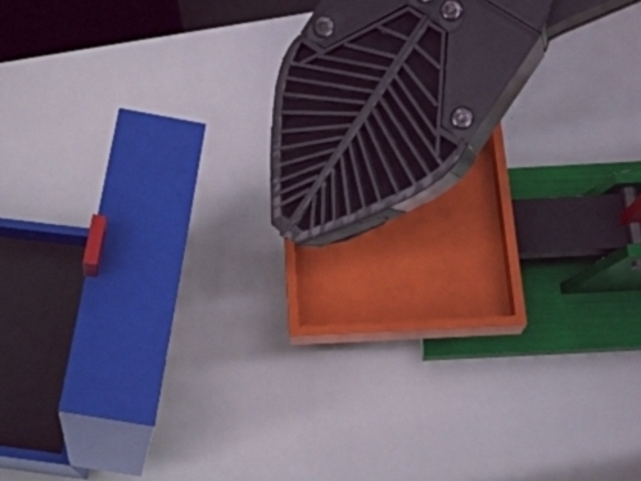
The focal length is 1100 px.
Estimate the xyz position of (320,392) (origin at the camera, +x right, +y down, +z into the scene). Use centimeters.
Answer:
(0.0, 5.1, 36.7)

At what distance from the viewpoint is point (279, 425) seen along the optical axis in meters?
0.36

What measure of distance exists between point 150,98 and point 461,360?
14.7 centimetres

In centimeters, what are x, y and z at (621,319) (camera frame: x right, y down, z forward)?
(9.9, 2.6, 37.0)

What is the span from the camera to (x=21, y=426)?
341 mm

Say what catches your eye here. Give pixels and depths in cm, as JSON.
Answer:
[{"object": "blue box", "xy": [30, 396], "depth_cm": 34.4}]

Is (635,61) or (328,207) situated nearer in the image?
(328,207)

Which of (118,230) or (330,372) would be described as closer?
(118,230)

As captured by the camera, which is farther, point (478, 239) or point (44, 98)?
point (44, 98)

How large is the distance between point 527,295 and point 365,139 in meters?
0.14

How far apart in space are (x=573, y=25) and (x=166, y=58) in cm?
19.1

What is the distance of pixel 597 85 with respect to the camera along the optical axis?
408mm

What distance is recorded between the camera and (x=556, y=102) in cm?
40.6

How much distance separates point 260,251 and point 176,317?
0.04 m

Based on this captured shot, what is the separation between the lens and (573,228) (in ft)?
1.15

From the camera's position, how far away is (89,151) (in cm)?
39.7

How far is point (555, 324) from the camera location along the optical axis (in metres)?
0.37

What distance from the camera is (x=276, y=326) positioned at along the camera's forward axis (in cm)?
37.5
